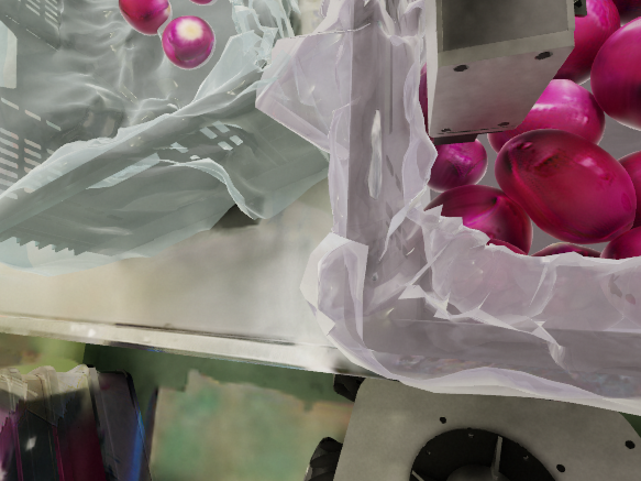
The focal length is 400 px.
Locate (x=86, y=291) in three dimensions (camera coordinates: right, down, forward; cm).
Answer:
(-37.3, 8.1, 57.7)

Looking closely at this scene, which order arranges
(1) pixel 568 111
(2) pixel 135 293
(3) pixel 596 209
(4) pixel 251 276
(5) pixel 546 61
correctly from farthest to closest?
(2) pixel 135 293 → (4) pixel 251 276 → (1) pixel 568 111 → (3) pixel 596 209 → (5) pixel 546 61

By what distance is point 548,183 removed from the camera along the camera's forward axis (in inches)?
12.15

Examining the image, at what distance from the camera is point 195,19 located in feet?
1.79

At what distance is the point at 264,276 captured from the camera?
0.49 meters

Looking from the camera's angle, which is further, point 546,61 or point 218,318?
point 218,318

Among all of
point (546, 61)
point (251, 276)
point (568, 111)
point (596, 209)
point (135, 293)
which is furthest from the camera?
point (135, 293)

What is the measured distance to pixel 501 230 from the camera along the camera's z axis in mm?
339

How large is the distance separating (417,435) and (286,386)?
19.96 inches

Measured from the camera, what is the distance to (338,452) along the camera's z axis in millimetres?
1039

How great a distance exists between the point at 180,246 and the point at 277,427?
89.1cm

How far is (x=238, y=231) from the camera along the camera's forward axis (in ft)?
1.71

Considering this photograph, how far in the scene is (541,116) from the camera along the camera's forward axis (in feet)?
1.19

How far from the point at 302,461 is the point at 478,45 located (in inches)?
49.52

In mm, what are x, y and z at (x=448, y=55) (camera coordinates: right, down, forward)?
(45, -70, 165)

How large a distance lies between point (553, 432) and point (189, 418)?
1035mm

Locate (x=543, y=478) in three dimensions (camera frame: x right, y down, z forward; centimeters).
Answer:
(36.2, 40.6, 77.2)

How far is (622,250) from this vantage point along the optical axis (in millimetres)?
290

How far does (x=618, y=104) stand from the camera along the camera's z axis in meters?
0.34

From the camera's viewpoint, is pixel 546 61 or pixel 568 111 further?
pixel 568 111

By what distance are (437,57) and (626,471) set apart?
85.5cm

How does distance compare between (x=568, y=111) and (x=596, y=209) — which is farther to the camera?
(x=568, y=111)

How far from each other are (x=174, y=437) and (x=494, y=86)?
58.09 inches
